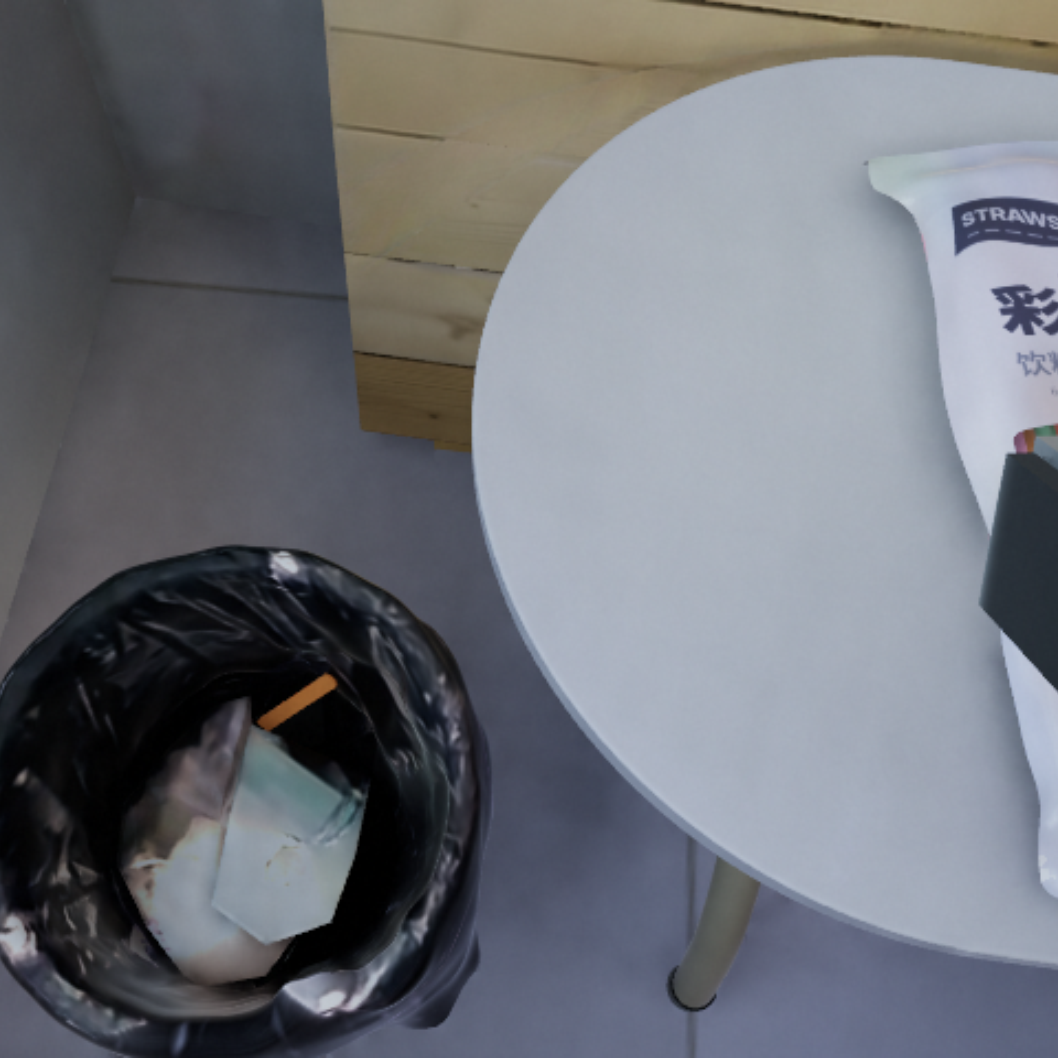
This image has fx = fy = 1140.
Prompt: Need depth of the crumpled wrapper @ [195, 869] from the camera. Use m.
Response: 0.622 m

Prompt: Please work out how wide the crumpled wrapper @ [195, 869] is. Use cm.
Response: 13.2 cm

